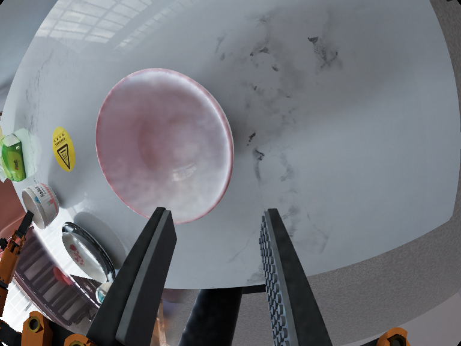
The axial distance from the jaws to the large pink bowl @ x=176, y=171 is 14.4 cm.
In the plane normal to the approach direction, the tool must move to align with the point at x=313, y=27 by 9.9 cm right and 13.9 cm up.
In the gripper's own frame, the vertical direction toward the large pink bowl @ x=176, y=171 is down.
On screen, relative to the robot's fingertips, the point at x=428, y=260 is lower.
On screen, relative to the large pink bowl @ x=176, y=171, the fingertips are lower.
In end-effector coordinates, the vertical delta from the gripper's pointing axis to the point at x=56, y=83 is 11.2 cm up.
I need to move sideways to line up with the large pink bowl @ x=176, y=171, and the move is 6.2 cm left.
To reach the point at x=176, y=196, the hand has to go left.
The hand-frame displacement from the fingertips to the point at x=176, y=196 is 5.7 cm left, 5.9 cm down and 11.5 cm forward.
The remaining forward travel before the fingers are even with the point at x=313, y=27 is 14.4 cm.
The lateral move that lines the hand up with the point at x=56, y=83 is 33.2 cm left.
